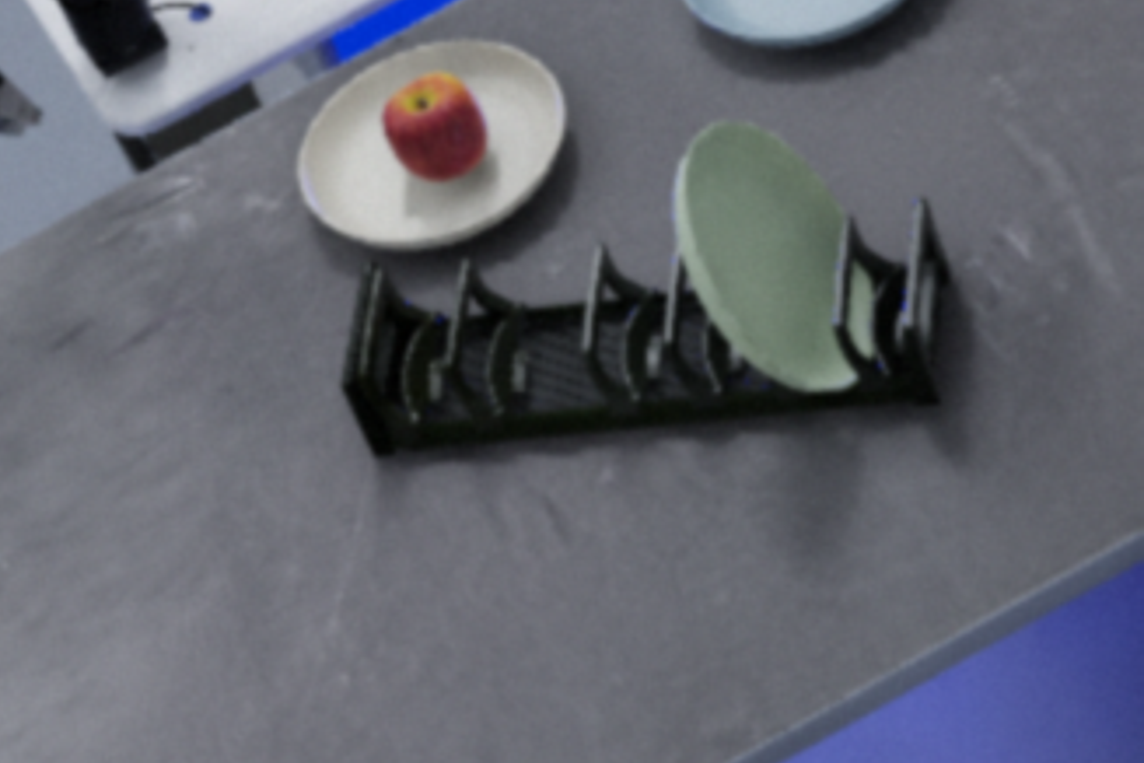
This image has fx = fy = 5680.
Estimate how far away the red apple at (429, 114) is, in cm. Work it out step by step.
Real span: about 7.7 cm
Endpoints: (412, 80), (460, 177)
Span in pixels = sqrt((460 - 412)^2 + (177 - 80)^2) = 108 px
Depth = focal length * real span / span in pixels = 5680 * 7.7 / 108 = 405.0 cm
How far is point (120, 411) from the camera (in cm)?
399.2
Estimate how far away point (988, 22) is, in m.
3.979
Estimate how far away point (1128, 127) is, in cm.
386.9
